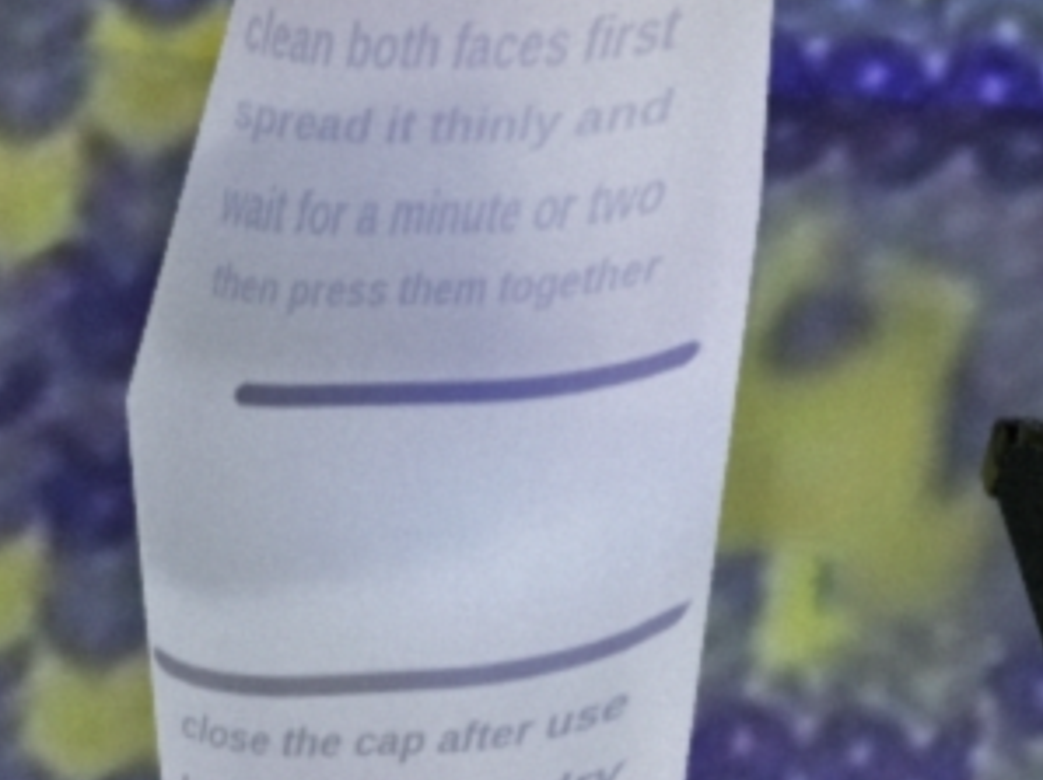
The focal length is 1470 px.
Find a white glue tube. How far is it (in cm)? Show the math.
Pixel: (386, 236)
Endpoints: (133, 489), (716, 516)
Size in pixels = sqrt((716 - 133)^2 + (516 - 489)^2) = 584 px
Real size: about 4.3 cm
Distance = focal length * real size / size in pixels = 1470 * 4.3 / 584 = 10.8 cm
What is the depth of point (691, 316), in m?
0.106
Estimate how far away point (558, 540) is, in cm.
10.4
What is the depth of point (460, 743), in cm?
10.5
